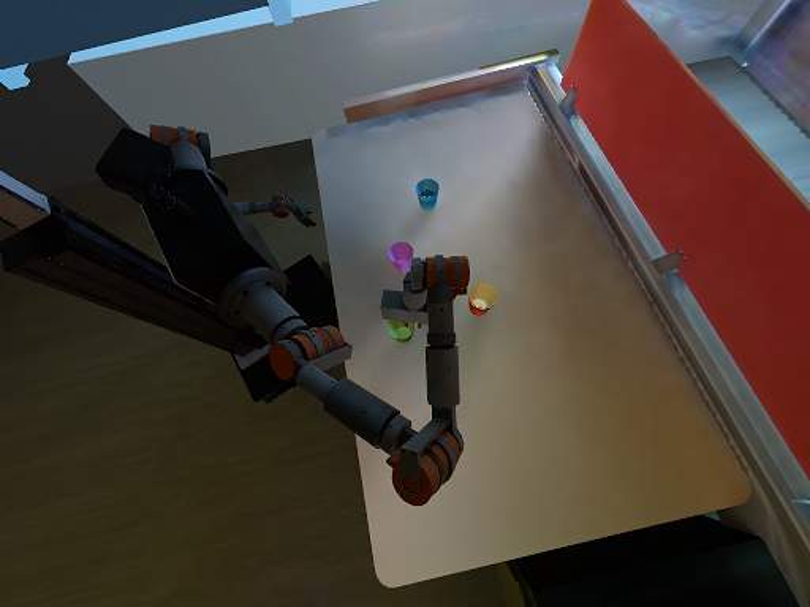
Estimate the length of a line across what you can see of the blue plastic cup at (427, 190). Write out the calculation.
Real size ≈ 10.1 cm
Opposite edges: (427, 179), (427, 210)
Size in the image = 210 - 179 = 31 px
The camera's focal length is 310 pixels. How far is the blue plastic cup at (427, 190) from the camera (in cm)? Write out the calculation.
Distance from the camera = focal length · real size / size in the image = 310 · 10.1 / 31 = 101.0 cm
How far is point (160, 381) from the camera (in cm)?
172.5
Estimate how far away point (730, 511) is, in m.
0.819
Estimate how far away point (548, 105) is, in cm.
118.6
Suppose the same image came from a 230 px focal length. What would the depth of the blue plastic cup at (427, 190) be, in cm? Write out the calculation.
Distance from the camera = focal length · real size / size in the image = 230 · 10.1 / 31 = 74.9 cm
